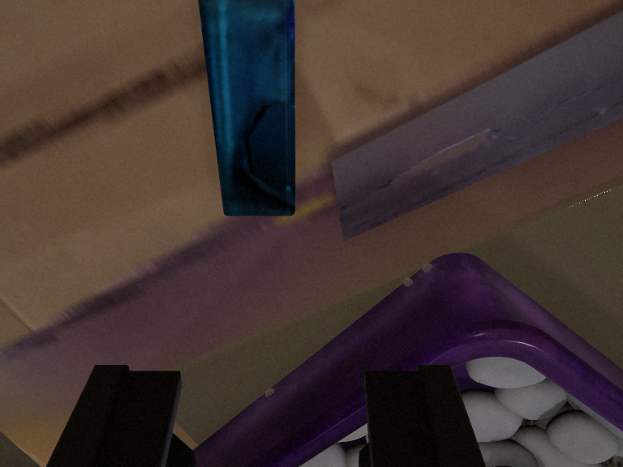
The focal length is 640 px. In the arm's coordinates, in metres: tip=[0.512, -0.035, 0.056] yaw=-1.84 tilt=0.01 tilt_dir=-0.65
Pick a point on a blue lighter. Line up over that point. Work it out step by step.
Blue lighter: pixel (265, 44)
Spot straight below the gripper: (289, 133)
Error right in the picture ≈ -0.006 m
Error up in the picture ≈ 0.024 m
Picture right, in the arm's axes = (cos(yaw), sin(yaw)) = (cos(-1.84), sin(-1.84)) = (-0.266, -0.964)
Picture up, in the arm's axes = (-sin(yaw), cos(yaw)) = (0.964, -0.266)
Move = error right × picture right + error up × picture up = -0.006 × (-0.266, -0.964) + 0.024 × (0.964, -0.266) = (0.025, -0.001) m
New position = tip + move = (0.512, -0.035) + (0.025, -0.001) = (0.537, -0.036) m
Length of the move = √(0.025² + (-0.001)²) = 0.025 m
Lined up before moving (within 0.02 m)? 0.025 ≥ 0.02, so no
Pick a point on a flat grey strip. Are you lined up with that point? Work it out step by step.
Flat grey strip: pixel (366, 190)
Spot straight below the gripper: (289, 133)
Error right in the picture ≈ 0.022 m
Error up in the picture ≈ -0.023 m
Picture right, in the arm's axes = (cos(yaw), sin(yaw)) = (cos(-1.84), sin(-1.84)) = (-0.266, -0.964)
Picture up, in the arm's axes = (-sin(yaw), cos(yaw)) = (0.964, -0.266)
Move = error right × picture right + error up × picture up = 0.022 × (-0.266, -0.964) + (-0.023) × (0.964, -0.266) = (-0.028, -0.015) m
New position = tip + move = (0.512, -0.035) + (-0.028, -0.015) = (0.484, -0.050) m
Length of the move = √((-0.028)² + (-0.015)²) = 0.032 m
Lined up (within 0.02 m)? 0.032 ≥ 0.02, so no
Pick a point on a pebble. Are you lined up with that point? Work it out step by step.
Pebble: pixel (588, 437)
Spot straight below the gripper: (289, 133)
Error right in the picture ≈ 0.106 m
Error up in the picture ≈ -0.115 m
Picture right, in the arm's axes = (cos(yaw), sin(yaw)) = (cos(-1.84), sin(-1.84)) = (-0.266, -0.964)
Picture up, in the arm's axes = (-sin(yaw), cos(yaw)) = (0.964, -0.266)
Move = error right × picture right + error up × picture up = 0.106 × (-0.266, -0.964) + (-0.115) × (0.964, -0.266) = (-0.139, -0.072) m
New position = tip + move = (0.512, -0.035) + (-0.139, -0.072) = (0.373, -0.107) m
Length of the move = √((-0.139)² + (-0.072)²) = 0.157 m
Lined up (within 0.02 m)? 0.157 ≥ 0.02, so no
